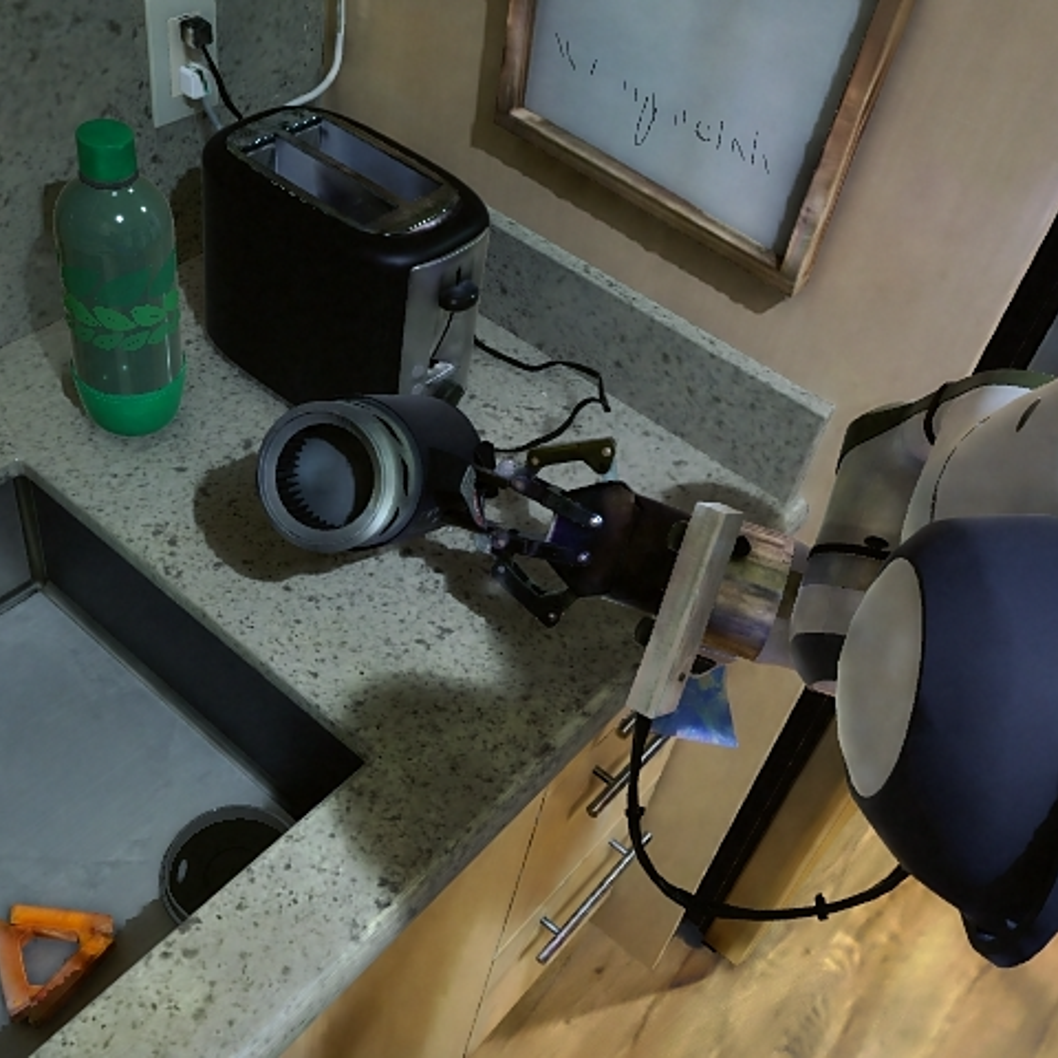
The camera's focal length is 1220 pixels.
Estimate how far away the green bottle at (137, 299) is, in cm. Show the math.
Real size: about 8.5 cm
Edge pixels: (64, 308), (178, 295)
Apparent size = sqrt((178 - 64)^2 + (308 - 295)^2) = 115 px
Depth = focal length * real size / apparent size = 1220 * 8.5 / 115 = 90.2 cm
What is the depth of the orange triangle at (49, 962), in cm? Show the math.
Real size: about 7.9 cm
Edge pixels: (43, 1026), (56, 908)
Apparent size = sqrt((56 - 43)^2 + (1026 - 908)^2) = 119 px
Depth = focal length * real size / apparent size = 1220 * 7.9 / 119 = 81.0 cm
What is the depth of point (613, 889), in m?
1.60
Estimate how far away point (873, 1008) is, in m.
1.65
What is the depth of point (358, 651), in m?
0.88
